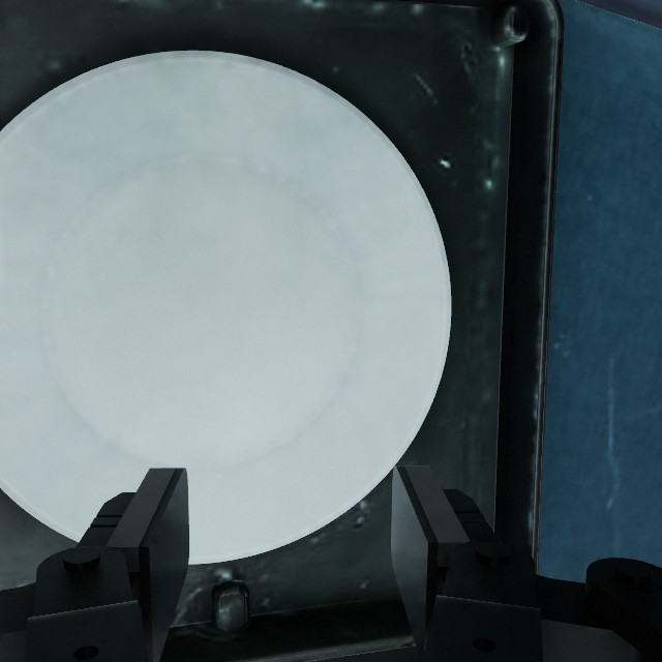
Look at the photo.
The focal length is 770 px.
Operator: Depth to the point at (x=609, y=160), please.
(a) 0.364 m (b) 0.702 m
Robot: a
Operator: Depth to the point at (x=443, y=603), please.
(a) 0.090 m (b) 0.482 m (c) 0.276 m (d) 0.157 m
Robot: a
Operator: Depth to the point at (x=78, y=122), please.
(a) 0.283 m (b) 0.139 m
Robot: a
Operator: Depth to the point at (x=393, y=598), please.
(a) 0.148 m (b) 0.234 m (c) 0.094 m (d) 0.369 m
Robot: d
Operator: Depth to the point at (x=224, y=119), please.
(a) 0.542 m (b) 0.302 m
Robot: b
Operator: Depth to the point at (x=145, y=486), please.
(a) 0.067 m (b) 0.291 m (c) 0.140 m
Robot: c
